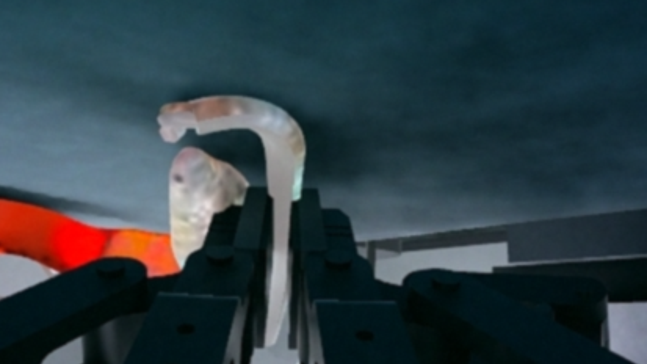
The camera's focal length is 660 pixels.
(1) Range to the curved whitish strip located at (290, 167), in millimeters?
Solution: 136 millimetres or so.
(2) Which is further into the scene, the point at (392, 41) or the point at (303, 350)?
Solution: I'd go with the point at (303, 350).
(3) Estimate depth: the point at (18, 8). Answer in millimeters.
Solution: Roughly 86 millimetres from the viewpoint.
(4) Tell me the distance between the camera and the point at (345, 320). Answer in millimeters.
Solution: Estimated at 92 millimetres.
(5) I want to know how far the point at (318, 43) is from the camera. Answer in millimeters.
Solution: Looks like 95 millimetres.
